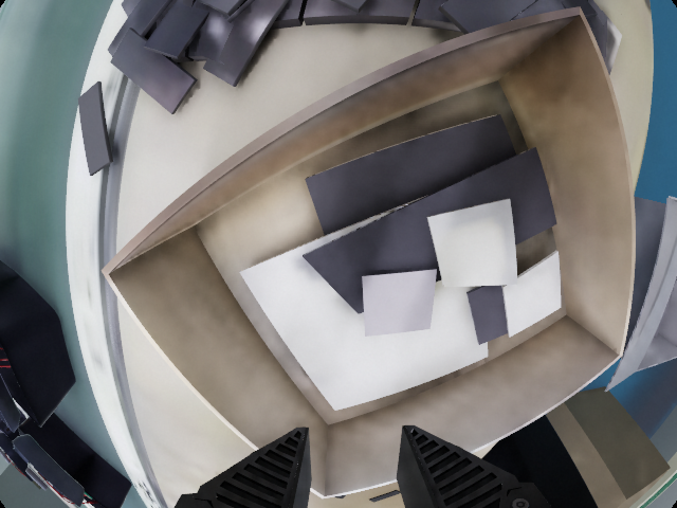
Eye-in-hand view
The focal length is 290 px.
what is distance between the dark grey rectangular sheet @ (x=417, y=182) and the pale grey square card @ (x=394, y=300)
I need it in centimeters. Return JSON.
=> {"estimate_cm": 6.1}
With the gripper opened to 7 cm, will the pale grey square card @ (x=394, y=300) fit between the fingers? Return JSON.
=> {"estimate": true}
the depth at the dark grey rectangular sheet @ (x=417, y=182) (centimeters)? Return JSON.
=> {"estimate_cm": 13.3}
